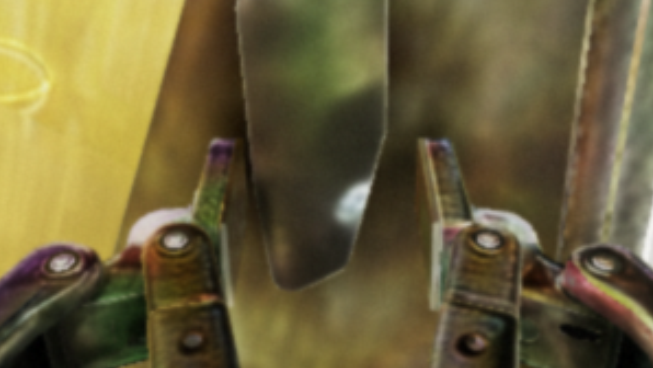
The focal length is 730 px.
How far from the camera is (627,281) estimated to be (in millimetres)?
121

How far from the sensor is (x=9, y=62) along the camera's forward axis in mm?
1030

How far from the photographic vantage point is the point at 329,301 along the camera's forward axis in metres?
0.208

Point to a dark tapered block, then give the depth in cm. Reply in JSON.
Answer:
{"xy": [336, 3], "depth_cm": 13.9}

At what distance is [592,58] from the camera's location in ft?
0.431

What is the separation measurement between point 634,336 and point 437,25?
7.5 centimetres

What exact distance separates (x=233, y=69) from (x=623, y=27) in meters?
0.083

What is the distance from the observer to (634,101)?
0.448 ft

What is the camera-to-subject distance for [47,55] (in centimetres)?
102.0

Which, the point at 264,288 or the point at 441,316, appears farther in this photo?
the point at 264,288

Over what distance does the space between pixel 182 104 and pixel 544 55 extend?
0.084 meters

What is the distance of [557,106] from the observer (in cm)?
16.7

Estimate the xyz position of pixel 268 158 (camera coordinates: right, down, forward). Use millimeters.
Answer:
(-13, -6, 162)

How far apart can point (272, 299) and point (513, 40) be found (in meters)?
0.099

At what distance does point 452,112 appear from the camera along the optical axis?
6.69 inches

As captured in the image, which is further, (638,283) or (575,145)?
(575,145)

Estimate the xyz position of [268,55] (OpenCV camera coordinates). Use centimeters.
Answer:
(-1.2, -2.6, 14.6)

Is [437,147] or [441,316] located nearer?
[441,316]
